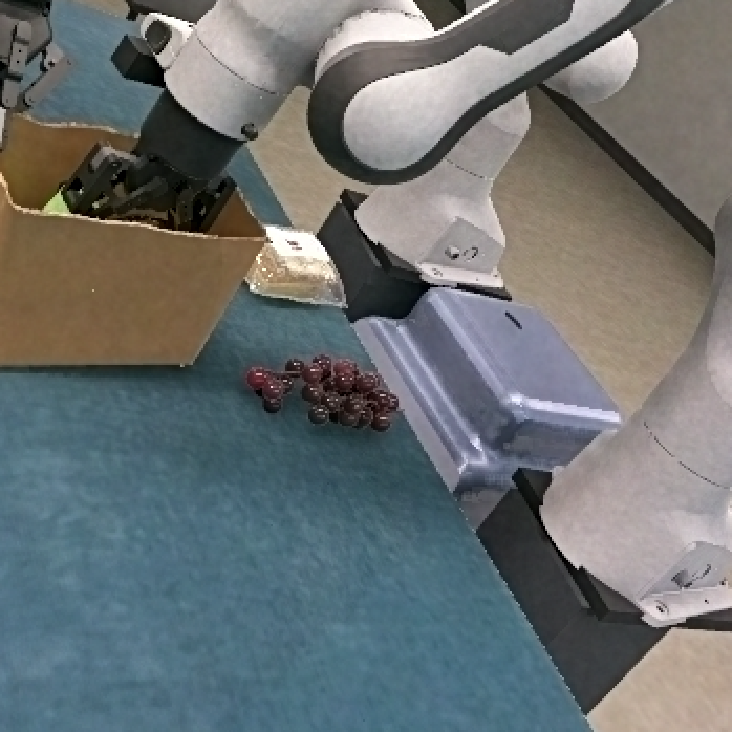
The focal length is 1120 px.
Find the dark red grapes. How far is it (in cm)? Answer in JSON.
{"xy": [357, 393], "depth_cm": 103.9}
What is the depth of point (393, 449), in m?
1.059
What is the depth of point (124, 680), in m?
0.694
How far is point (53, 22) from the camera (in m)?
1.518
